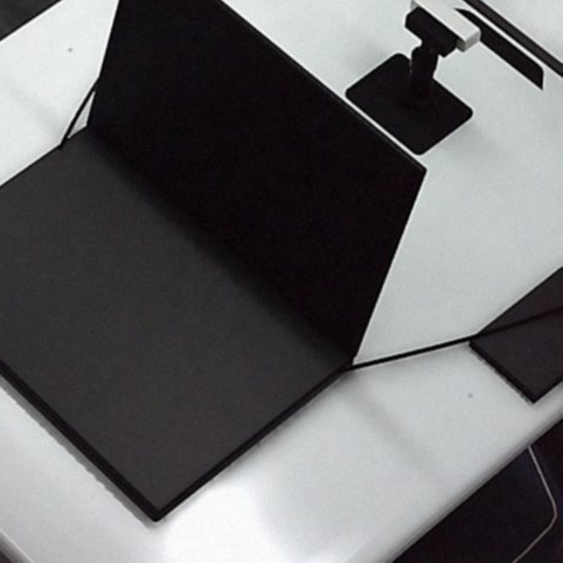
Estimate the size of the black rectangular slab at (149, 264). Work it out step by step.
Physical size ≈ 40.7 cm
Edges: (33, 406), (308, 71)
Size in pixels = √((308 - 33)² + (406 - 71)²) = 433 px
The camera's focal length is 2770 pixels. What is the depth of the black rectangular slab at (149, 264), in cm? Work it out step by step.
Depth = focal length × physical size / size in pixels = 2770 × 40.7 / 433 = 260.4 cm
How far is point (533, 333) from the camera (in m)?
2.660
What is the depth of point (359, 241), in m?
2.561
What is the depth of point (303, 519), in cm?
254.2
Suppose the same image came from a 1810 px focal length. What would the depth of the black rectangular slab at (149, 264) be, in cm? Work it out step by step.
Depth = focal length × physical size / size in pixels = 1810 × 40.7 / 433 = 170.1 cm
